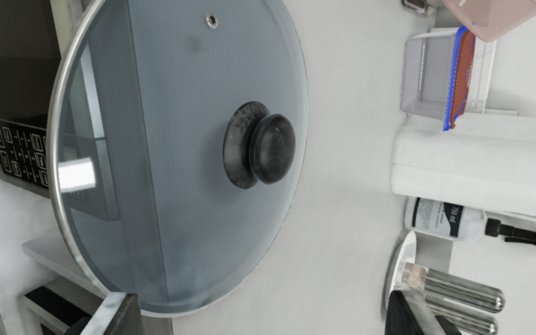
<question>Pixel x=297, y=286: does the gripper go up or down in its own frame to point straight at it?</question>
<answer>Down</answer>
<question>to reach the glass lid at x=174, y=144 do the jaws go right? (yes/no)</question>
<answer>No</answer>
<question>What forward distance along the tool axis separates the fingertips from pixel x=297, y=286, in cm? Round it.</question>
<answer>About 29 centimeters</answer>
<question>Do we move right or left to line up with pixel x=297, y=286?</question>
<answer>Right</answer>
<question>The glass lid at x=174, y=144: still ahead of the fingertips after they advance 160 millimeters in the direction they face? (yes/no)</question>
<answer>No</answer>
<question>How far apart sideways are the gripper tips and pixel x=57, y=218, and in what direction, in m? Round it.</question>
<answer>0.10 meters to the left</answer>
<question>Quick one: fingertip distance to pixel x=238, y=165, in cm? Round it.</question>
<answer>About 14 centimeters</answer>
